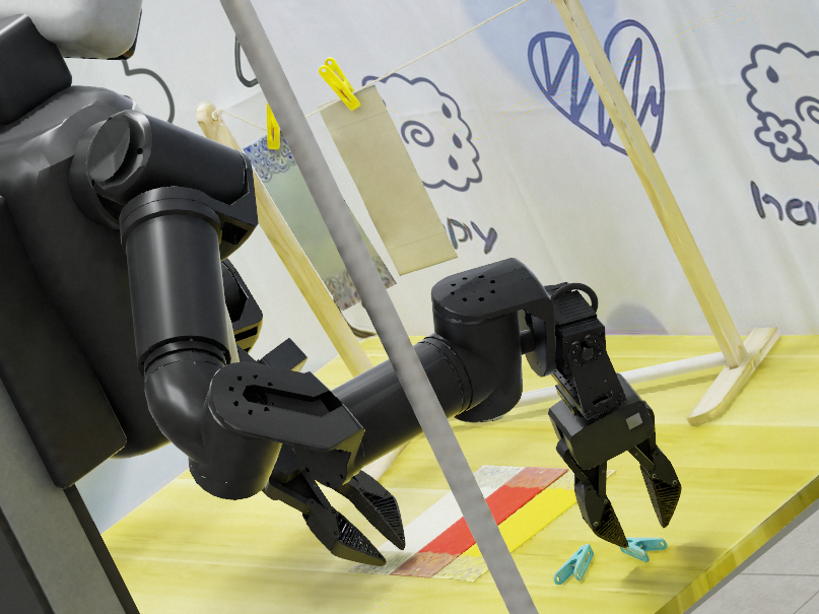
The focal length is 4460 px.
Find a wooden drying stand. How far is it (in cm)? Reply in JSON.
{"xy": [594, 57], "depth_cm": 446.2}
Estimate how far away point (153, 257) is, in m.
4.03
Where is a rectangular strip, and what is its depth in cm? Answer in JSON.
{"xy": [388, 207], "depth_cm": 463.4}
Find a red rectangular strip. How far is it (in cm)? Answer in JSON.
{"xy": [436, 553], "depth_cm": 450.3}
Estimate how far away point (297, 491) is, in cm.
450.5
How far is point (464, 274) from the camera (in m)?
4.06
